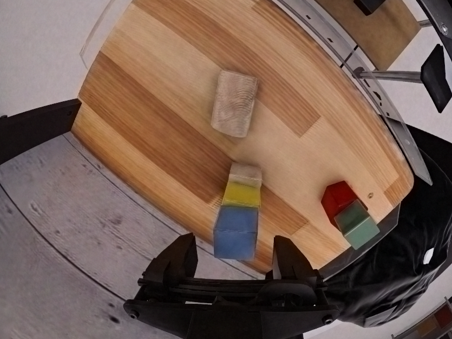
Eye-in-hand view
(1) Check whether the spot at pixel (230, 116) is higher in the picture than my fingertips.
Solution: Yes.
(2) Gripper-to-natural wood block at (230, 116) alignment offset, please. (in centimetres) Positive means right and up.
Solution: -0.4, 9.1
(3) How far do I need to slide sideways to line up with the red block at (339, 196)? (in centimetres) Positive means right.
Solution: 10.0
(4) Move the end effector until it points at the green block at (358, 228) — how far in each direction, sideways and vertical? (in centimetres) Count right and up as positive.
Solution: 10.4, 0.1
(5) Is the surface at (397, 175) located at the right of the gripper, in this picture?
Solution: Yes.
